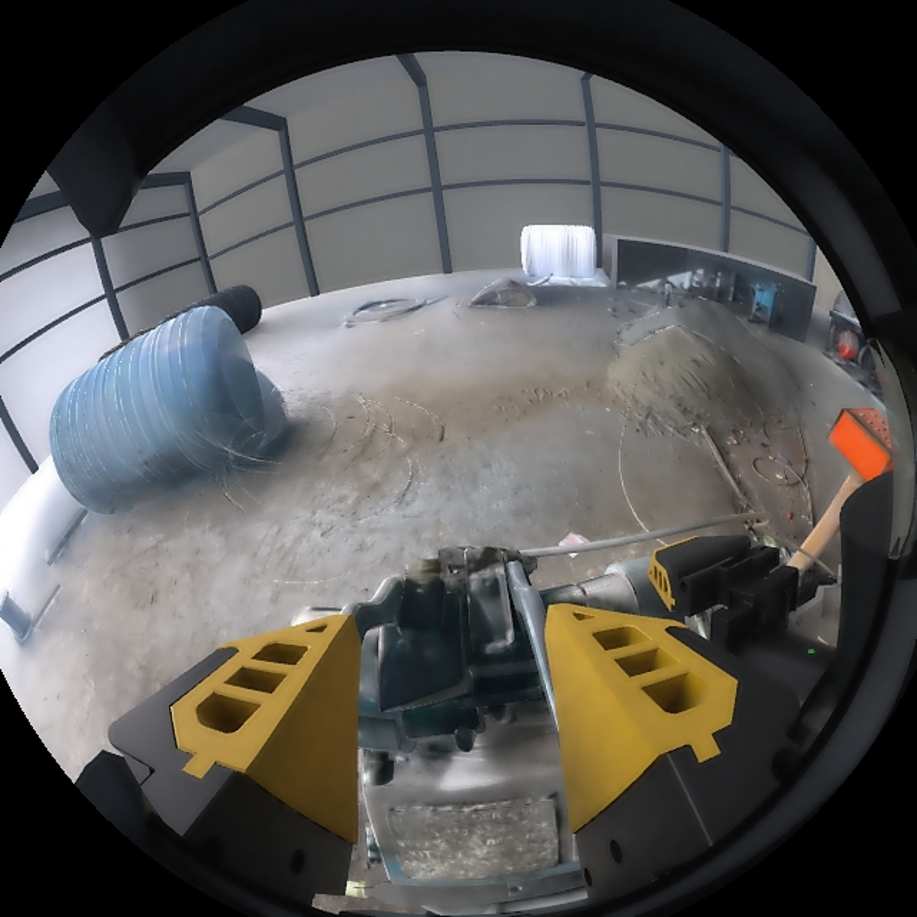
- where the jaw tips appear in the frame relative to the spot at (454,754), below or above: Above
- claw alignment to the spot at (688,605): Right 0.111 m, then down 0.036 m
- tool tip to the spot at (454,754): 0.223 m
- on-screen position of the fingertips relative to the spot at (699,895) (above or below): Above
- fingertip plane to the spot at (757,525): 0.160 m
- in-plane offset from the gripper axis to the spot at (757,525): Right 0.341 m, then down 0.092 m
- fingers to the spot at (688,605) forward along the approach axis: 0.026 m
